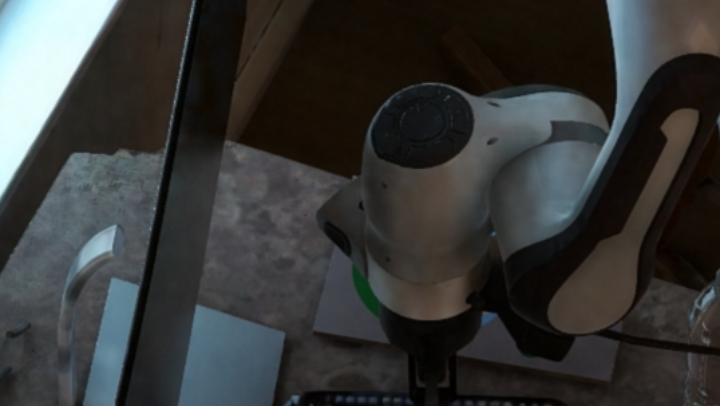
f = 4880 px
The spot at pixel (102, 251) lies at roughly 3.47 metres from the camera.
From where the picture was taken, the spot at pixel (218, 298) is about 3.71 metres away.
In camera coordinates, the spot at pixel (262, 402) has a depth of 3.64 metres.
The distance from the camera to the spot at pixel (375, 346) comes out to 3.68 metres.
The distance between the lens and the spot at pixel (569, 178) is 3.33 metres.
